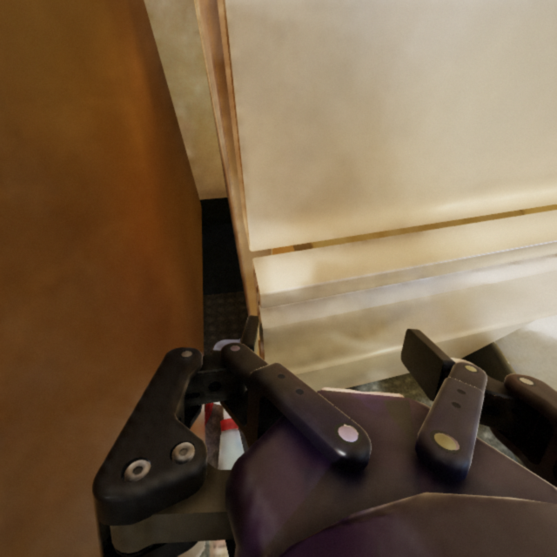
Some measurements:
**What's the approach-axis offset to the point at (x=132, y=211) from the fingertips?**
~3.8 inches

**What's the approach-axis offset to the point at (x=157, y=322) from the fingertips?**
~3.7 inches

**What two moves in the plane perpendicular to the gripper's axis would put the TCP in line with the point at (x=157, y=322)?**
6.4 inches left and 1.7 inches down

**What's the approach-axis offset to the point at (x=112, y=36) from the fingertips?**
~6.0 inches

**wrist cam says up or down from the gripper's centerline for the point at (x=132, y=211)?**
Up

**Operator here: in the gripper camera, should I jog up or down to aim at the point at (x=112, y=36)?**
Up

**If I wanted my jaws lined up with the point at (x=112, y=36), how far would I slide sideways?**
7.9 inches left

